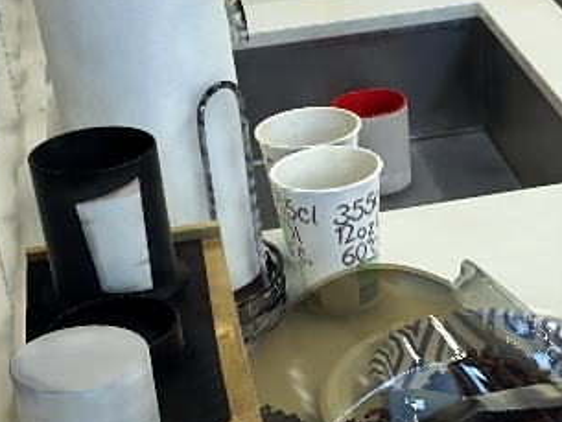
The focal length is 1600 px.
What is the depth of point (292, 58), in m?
1.942
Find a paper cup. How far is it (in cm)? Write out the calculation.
Position in the image: (339, 223)
Edge pixels: (285, 225), (379, 196)
Apparent size = √((379 - 285)² + (225 - 196)²) = 98 px
Actual size ≈ 7.7 cm
Distance from the camera = focal length · actual size / apparent size = 1600 · 7.7 / 98 = 125.7 cm
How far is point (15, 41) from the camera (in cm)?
153.1
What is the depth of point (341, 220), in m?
1.226
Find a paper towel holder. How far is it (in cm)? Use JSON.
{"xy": [266, 273], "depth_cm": 123.9}
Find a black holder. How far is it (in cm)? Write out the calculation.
Position in the image: (120, 251)
Edge pixels: (40, 224), (167, 210)
Apparent size = √((167 - 40)² + (224 - 210)²) = 128 px
Actual size ≈ 6.8 cm
Distance from the camera = focal length · actual size / apparent size = 1600 · 6.8 / 128 = 85.0 cm
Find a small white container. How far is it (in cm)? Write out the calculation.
Position in the image: (105, 376)
Edge pixels: (16, 406), (154, 383)
Apparent size = √((154 - 16)² + (406 - 383)²) = 140 px
Actual size ≈ 6.3 cm
Distance from the camera = focal length · actual size / apparent size = 1600 · 6.3 / 140 = 72.0 cm
